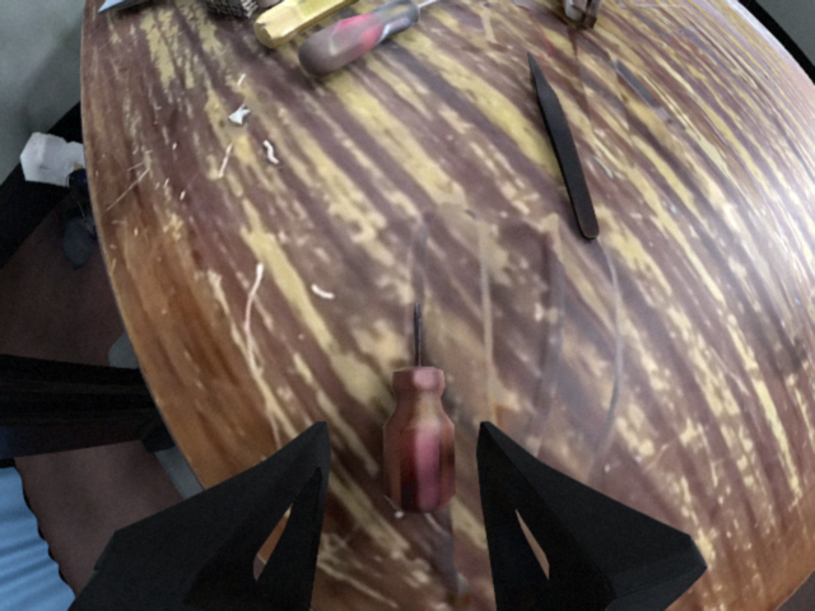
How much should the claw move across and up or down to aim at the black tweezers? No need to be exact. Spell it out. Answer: Three inches right / four inches up.
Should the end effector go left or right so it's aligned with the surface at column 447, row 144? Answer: Right.
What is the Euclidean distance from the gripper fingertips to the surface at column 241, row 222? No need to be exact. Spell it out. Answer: Four inches.
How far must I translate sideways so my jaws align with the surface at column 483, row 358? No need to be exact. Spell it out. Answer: One inch right.
